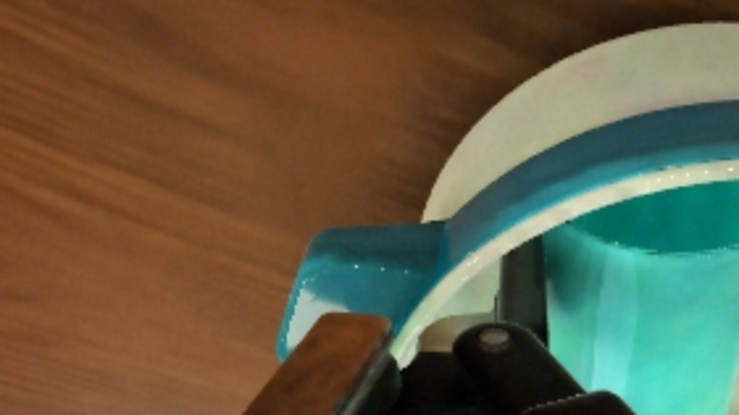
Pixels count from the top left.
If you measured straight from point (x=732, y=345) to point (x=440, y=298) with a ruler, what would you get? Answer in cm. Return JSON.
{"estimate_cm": 6.0}
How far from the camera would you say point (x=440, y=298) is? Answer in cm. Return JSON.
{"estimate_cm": 14.1}
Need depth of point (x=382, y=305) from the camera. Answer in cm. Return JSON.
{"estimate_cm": 15.1}
